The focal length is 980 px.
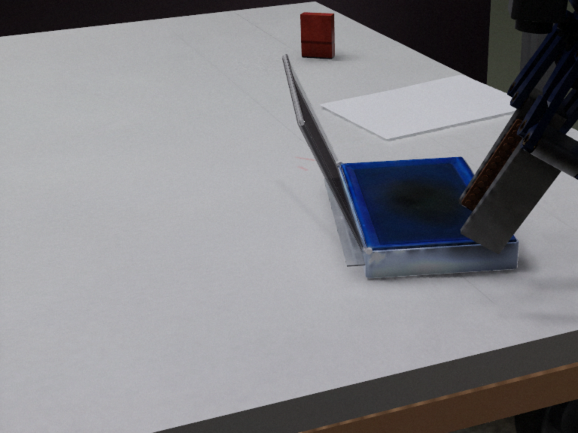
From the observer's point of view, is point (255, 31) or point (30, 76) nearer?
point (30, 76)

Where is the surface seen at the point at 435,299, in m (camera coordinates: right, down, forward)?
(0.077, 0.044, 0.517)

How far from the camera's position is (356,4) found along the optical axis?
2212mm

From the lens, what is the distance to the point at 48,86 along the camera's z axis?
91.9cm

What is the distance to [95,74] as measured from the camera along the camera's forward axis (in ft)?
3.12

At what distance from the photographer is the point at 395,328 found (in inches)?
19.34

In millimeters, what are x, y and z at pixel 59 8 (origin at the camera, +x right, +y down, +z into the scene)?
(-467, -422, 1993)

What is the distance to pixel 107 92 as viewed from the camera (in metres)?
0.89

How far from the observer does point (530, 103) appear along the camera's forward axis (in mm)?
485

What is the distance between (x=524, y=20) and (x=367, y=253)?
15.4 centimetres

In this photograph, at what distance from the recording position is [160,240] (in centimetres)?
59.7

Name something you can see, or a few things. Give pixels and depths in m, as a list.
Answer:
- small red box (323,31): 0.959 m

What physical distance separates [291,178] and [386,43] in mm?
382

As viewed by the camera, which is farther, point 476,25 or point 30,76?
point 476,25

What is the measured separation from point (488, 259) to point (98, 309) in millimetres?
213

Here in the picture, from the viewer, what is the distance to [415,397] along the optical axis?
464 mm

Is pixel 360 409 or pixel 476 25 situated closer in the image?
pixel 360 409

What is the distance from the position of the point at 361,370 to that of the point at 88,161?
0.35 meters
